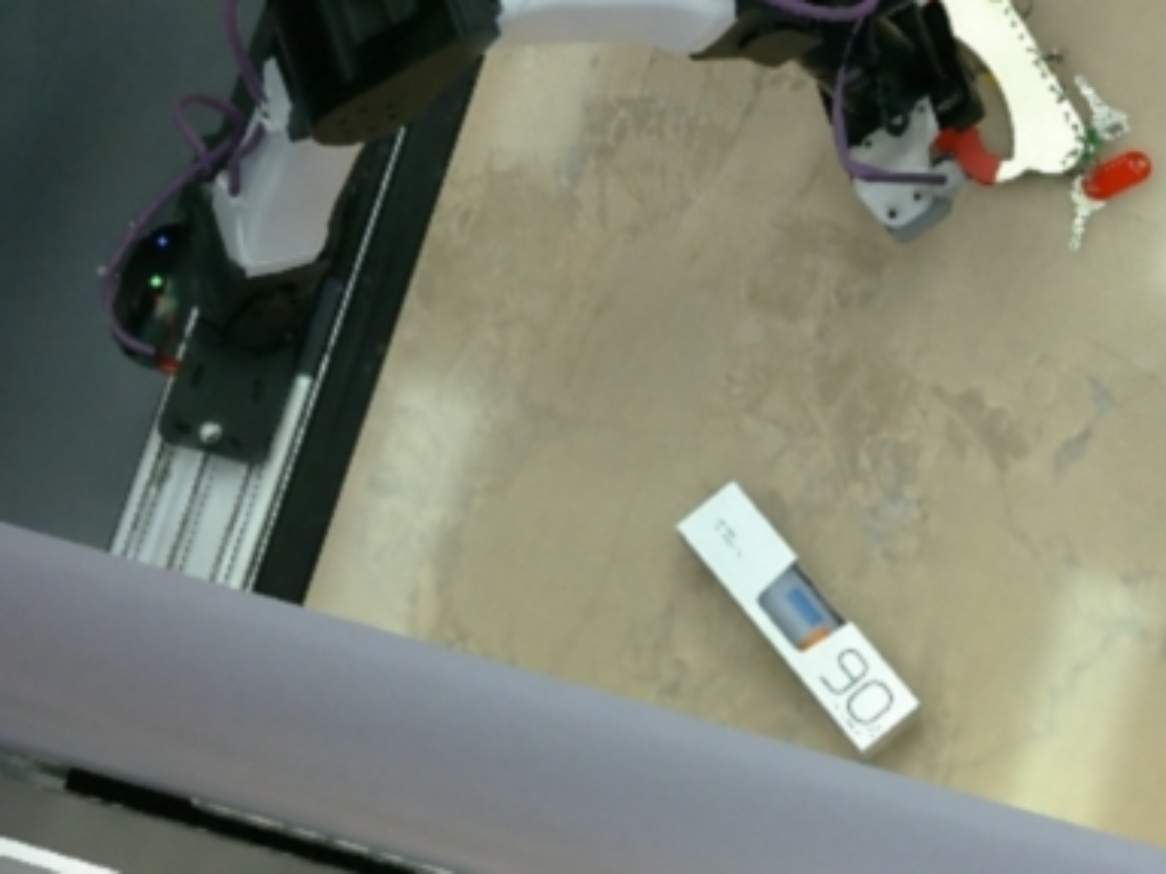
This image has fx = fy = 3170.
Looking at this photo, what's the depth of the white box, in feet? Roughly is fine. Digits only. 6
